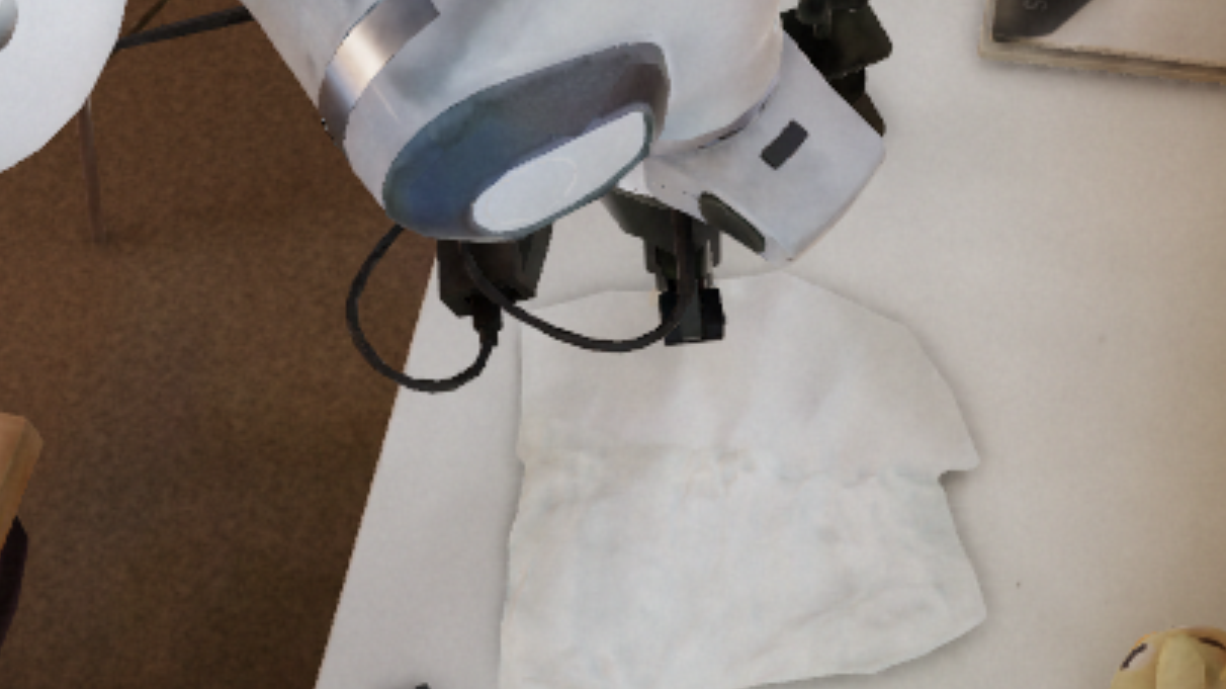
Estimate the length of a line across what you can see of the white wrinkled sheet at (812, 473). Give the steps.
Physical size ~ 21.5 cm
Edges: (516, 516), (976, 450)
Size in pixels = sqrt((976 - 516)**2 + (516 - 450)**2) = 465 px
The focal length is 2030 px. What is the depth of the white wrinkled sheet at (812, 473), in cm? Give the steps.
Depth = focal length * physical size / size in pixels = 2030 * 21.5 / 465 = 93.9 cm
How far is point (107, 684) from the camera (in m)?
1.887
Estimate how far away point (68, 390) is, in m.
2.038
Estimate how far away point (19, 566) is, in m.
1.154
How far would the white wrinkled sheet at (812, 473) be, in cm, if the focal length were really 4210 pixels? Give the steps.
Depth = focal length * physical size / size in pixels = 4210 * 21.5 / 465 = 194.7 cm
